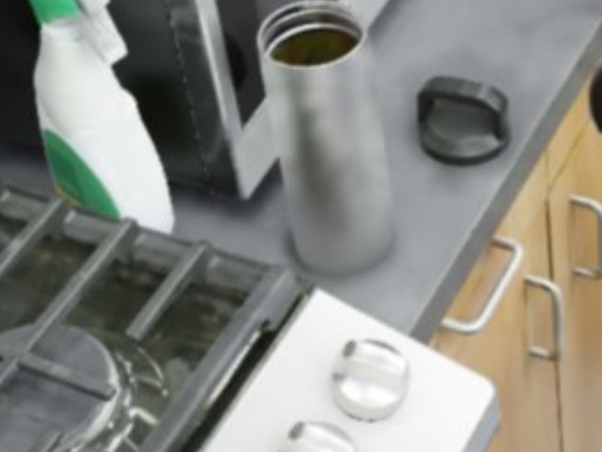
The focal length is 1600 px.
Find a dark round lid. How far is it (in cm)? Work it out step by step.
Position in the image: (469, 134)
Endpoints: (418, 121), (511, 121)
Size in the image = 511 - 418 = 93 px
Actual size ≈ 7.5 cm
Depth = focal length × actual size / size in the image = 1600 × 7.5 / 93 = 129.0 cm
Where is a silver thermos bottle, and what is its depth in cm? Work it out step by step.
Position in the image: (344, 220)
Endpoints: (307, 0), (346, 275)
Size in the image = √((346 - 307)² + (275 - 0)²) = 278 px
Actual size ≈ 20.6 cm
Depth = focal length × actual size / size in the image = 1600 × 20.6 / 278 = 118.6 cm
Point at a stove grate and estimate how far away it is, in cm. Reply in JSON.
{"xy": [14, 205], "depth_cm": 113.3}
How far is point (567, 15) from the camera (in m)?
1.379
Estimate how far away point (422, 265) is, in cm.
116.5
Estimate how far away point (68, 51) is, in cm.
105.9
